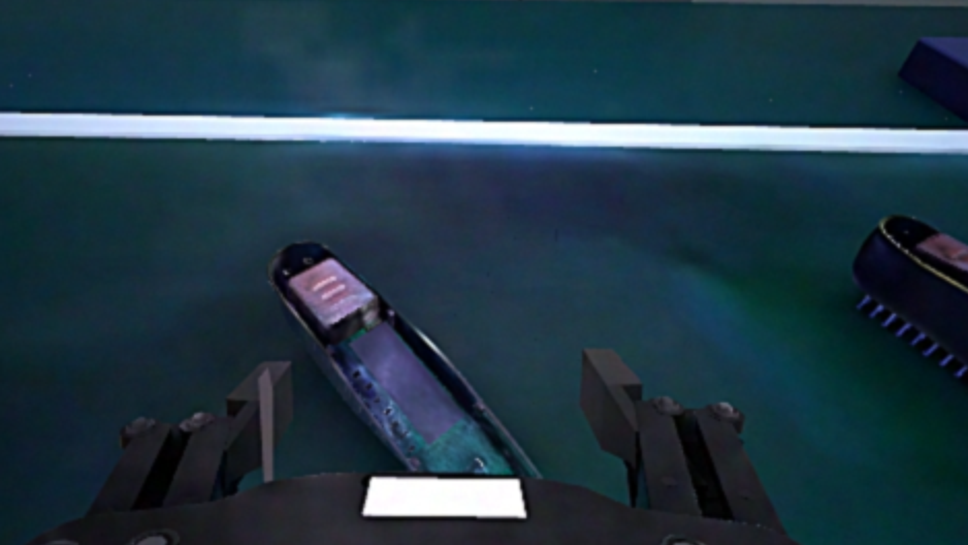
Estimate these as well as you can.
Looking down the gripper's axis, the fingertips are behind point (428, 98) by 422 millimetres.
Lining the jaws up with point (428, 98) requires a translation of 20 millimetres left and 106 millimetres up.
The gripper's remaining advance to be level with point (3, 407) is 132 millimetres.
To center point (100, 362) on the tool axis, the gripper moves 194 millimetres left and 62 millimetres down.
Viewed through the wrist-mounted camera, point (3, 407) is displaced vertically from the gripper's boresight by 77 millimetres down.
